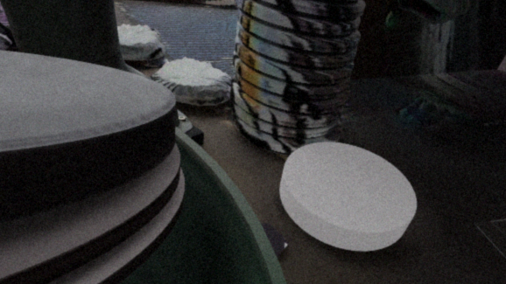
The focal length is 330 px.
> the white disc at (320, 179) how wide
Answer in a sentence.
My estimate is 0.204 m.
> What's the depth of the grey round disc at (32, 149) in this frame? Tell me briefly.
Maybe 0.089 m.
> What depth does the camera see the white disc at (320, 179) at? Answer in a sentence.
I'd say 0.516 m.
